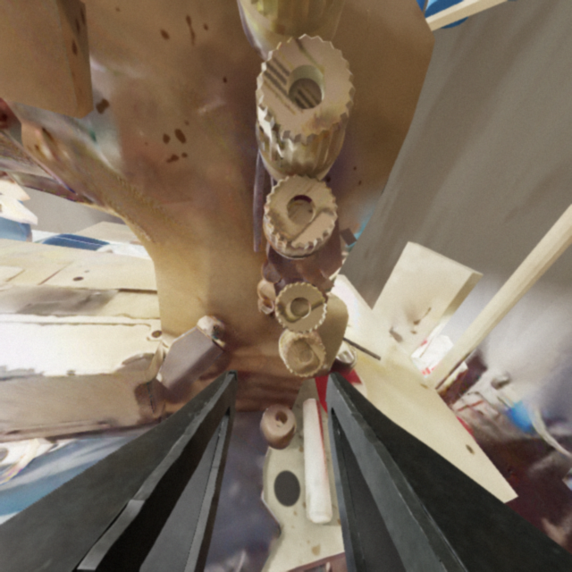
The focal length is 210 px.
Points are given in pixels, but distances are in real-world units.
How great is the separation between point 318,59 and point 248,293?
5.18 inches

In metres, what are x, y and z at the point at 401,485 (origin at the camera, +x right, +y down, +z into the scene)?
(0.021, 0.036, 0.037)

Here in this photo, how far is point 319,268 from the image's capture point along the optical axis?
13.1 centimetres

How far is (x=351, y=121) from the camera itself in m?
0.102

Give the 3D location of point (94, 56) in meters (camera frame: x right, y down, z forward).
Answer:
(-0.072, -0.086, 0.078)

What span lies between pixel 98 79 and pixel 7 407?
21.6 cm

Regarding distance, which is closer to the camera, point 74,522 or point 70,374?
point 74,522

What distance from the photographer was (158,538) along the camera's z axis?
57mm

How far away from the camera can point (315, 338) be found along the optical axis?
0.124 metres

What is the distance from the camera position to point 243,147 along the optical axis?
0.330 feet

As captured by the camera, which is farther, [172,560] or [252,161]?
[252,161]

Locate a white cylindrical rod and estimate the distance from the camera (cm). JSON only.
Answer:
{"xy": [315, 475], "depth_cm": 19.3}

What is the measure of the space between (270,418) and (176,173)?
241mm

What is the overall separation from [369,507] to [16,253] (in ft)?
1.220

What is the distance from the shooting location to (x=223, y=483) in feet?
0.608

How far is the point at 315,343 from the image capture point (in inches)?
4.82

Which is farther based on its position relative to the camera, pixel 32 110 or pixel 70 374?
pixel 70 374

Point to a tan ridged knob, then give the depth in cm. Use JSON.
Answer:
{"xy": [309, 358], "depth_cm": 12.5}

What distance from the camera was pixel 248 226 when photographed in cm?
12.8
